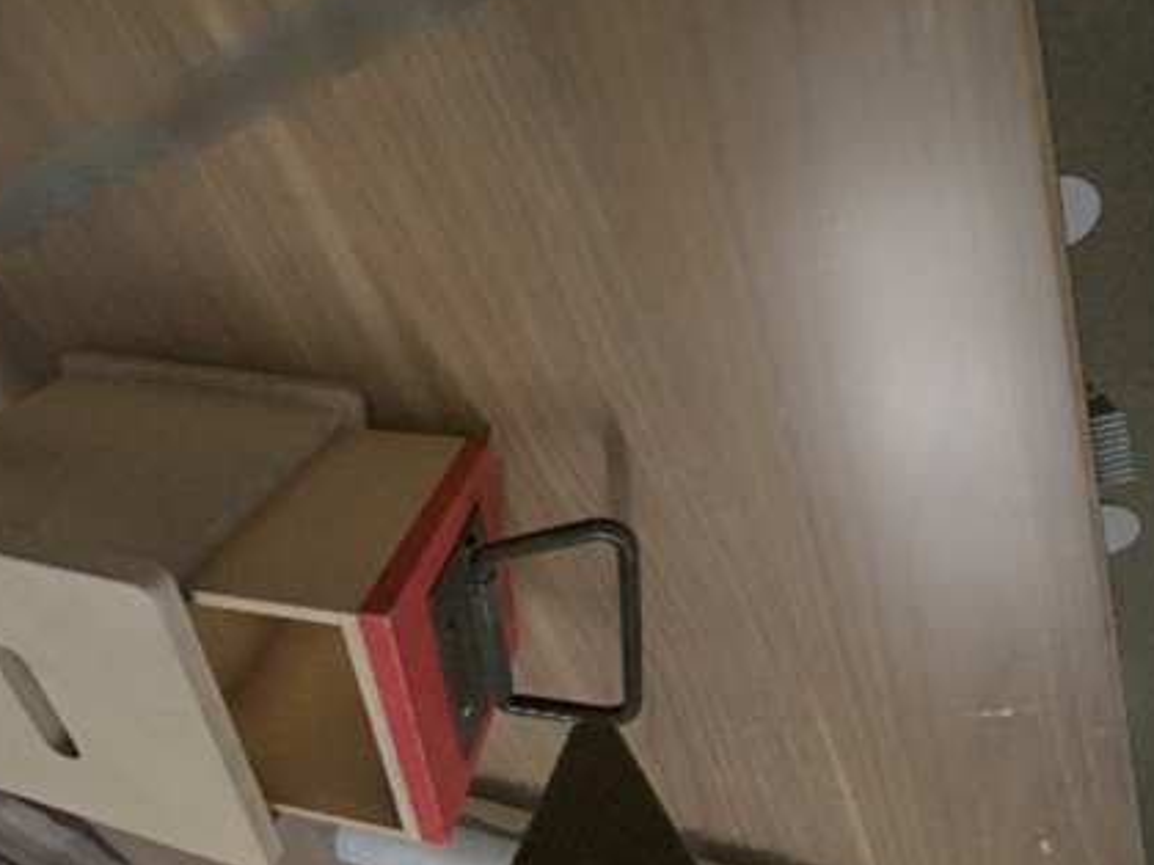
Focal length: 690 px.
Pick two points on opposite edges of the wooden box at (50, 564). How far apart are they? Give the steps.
True size ≈ 17.9 cm
Opposite edges: (5, 790), (93, 352)
Apparent size = √((93 − 5)² + (790 − 352)²) = 447 px
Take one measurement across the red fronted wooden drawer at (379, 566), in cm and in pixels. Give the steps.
True size ≈ 12.7 cm
Opposite edges: (307, 457), (489, 729)
Apparent size = √((489 − 307)² + (729 − 457)²) = 327 px
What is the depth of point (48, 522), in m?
0.219
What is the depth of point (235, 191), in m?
0.250
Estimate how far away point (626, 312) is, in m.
0.232
